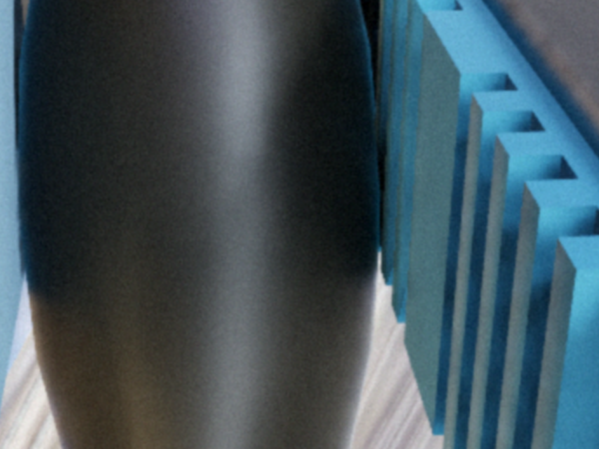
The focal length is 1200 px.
distance camera to pixel (84, 42) (centimeters): 6.7
depth to pixel (30, 145) (centimeters): 7.1
camera-to-pixel (79, 197) distance (centimeters): 6.8
